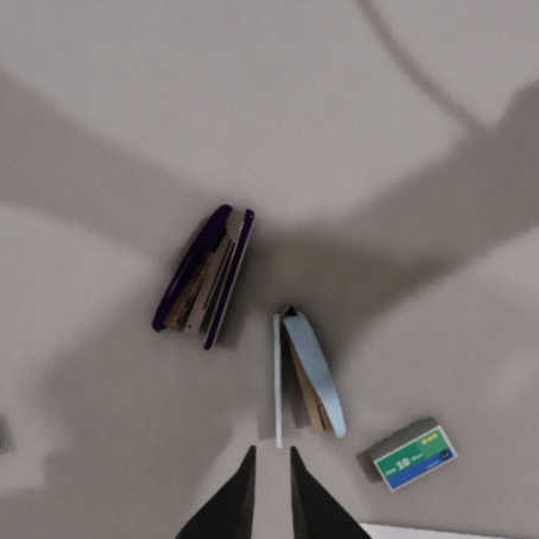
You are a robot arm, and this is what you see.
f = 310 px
Query: how far is the light blue stapler at column 305, row 353 from the purple stapler at column 219, row 238 in real life
Use mm.
Result: 91 millimetres.
Query: How long does the green blue staple box at column 396, row 460 measure from end to end, in mm?
Result: 53 millimetres.
Query: How far from the camera would you say the green blue staple box at column 396, row 460 is, in mm?
Result: 213 millimetres.
